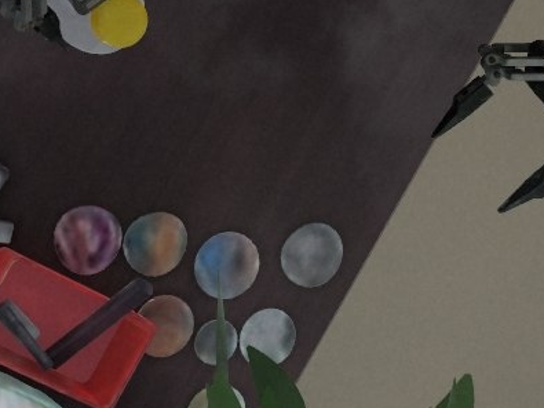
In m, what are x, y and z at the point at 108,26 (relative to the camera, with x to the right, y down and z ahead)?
(-0.119, -0.128, 1.571)

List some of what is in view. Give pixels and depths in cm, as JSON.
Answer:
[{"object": "purple coaster", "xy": [86, 229], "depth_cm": 184.9}, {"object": "teal orange coaster", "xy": [163, 237], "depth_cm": 187.9}]

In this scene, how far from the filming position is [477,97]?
169.6 centimetres

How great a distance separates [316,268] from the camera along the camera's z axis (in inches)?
76.60

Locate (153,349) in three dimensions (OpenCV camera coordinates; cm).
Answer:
(-10.3, 12.7, 190.2)

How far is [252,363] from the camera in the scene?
1.61 metres

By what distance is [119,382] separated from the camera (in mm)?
1846

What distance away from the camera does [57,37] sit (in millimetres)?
1620

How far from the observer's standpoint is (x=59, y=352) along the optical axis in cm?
184.0

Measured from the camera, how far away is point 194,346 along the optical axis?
6.292 feet

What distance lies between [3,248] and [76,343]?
0.10m

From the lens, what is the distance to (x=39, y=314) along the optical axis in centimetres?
185.0

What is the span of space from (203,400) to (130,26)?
1.537 ft
